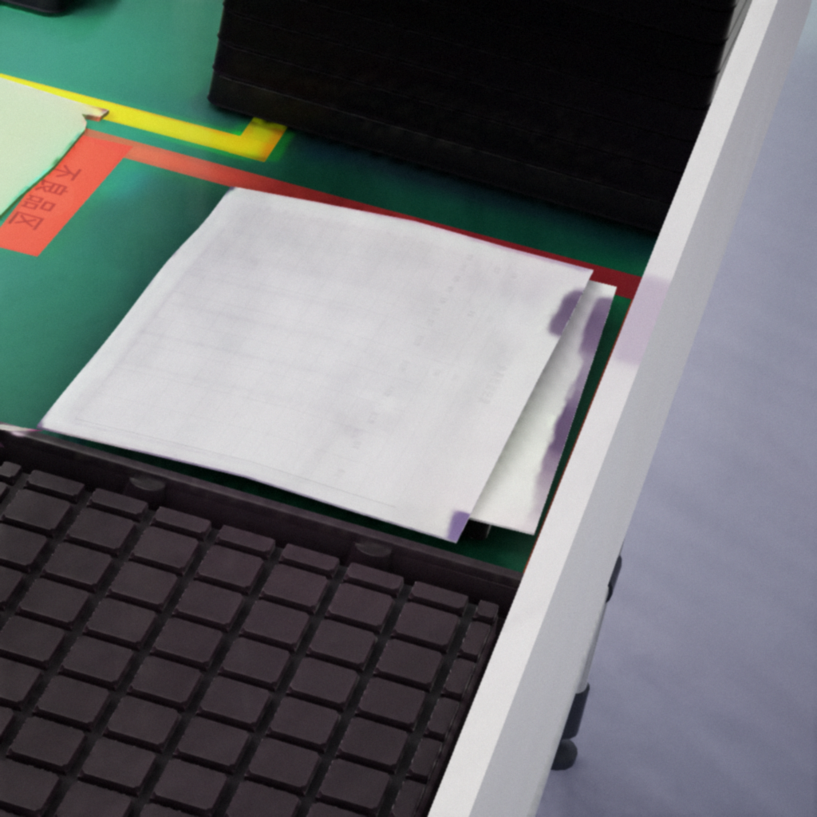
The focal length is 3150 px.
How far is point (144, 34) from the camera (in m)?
1.942
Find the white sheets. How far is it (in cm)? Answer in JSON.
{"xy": [396, 368], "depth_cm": 159.6}
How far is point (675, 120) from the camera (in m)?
1.794
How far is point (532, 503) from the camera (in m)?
1.518
